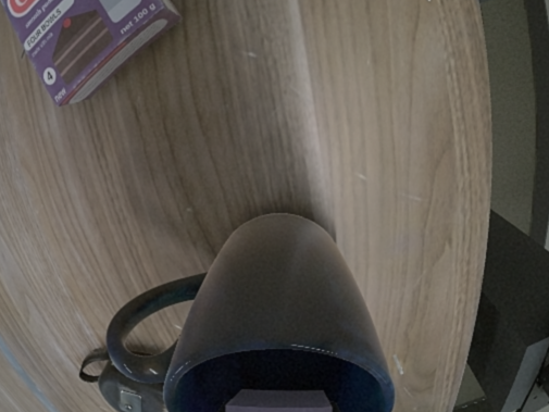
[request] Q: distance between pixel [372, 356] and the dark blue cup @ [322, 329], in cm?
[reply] 1.9 cm
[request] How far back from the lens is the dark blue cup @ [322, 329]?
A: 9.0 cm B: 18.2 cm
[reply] A
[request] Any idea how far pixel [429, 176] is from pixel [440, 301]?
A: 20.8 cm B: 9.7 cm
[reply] B
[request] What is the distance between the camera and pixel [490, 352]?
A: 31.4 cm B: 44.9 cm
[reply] A
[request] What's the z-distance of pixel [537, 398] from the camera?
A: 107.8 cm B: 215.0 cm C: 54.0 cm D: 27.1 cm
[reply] D
